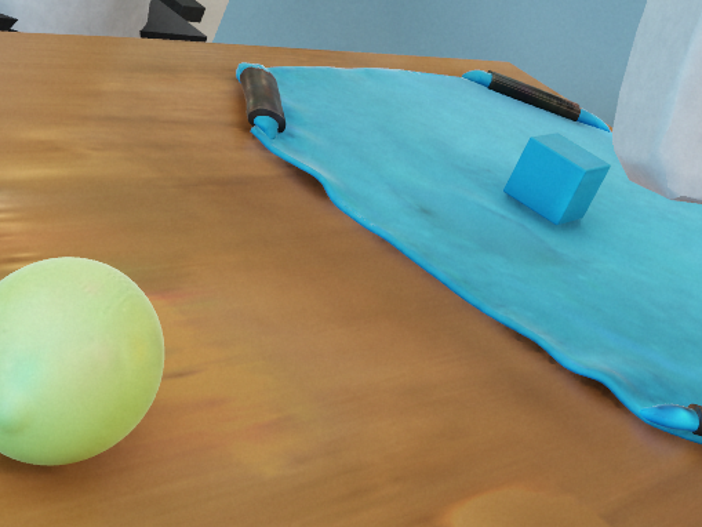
the blue block at (546, 171) distance from viewpoint	26.2 inches.
farthest of the point at (189, 276) and the green lime at (18, 366)	The point at (189, 276).
line length the green lime at (18, 366) to the blue block at (546, 171)	14.5 inches.
camera distance difference the point at (556, 152) vs the point at (442, 359)	6.0 inches.
sensor-to-point at (335, 520) distance	15.8 inches.
lens-to-point at (224, 330) distance	18.4 inches.
sensor-to-point at (651, 333) distance	23.9 inches.
